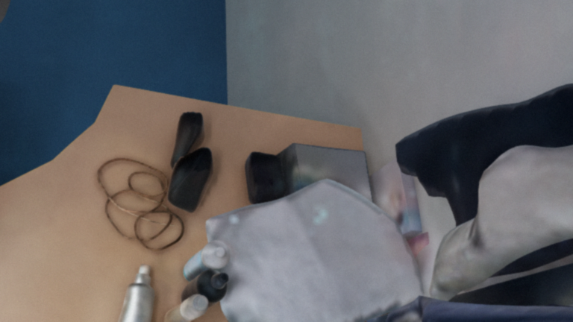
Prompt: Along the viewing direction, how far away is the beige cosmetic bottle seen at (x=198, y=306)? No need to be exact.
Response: The camera sees the beige cosmetic bottle seen at (x=198, y=306) at a depth of 84 centimeters.

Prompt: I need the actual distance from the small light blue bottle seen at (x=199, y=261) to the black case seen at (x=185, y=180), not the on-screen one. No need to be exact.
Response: The small light blue bottle seen at (x=199, y=261) and the black case seen at (x=185, y=180) are 13 centimeters apart.

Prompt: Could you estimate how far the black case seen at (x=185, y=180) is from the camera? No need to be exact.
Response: In this image, the depth of the black case seen at (x=185, y=180) is roughly 97 centimeters.

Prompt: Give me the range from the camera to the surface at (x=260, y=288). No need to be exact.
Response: The distance from the camera to the surface at (x=260, y=288) is 95 centimeters.

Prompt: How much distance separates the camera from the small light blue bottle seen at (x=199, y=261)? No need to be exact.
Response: The small light blue bottle seen at (x=199, y=261) sits 92 centimeters from the camera.

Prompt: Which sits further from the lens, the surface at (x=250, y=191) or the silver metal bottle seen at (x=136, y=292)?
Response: Looking at the silver metal bottle seen at (x=136, y=292) and the surface at (x=250, y=191), the one further back is the surface at (x=250, y=191).

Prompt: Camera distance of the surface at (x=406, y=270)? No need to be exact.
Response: The depth at the surface at (x=406, y=270) is 102 centimeters.

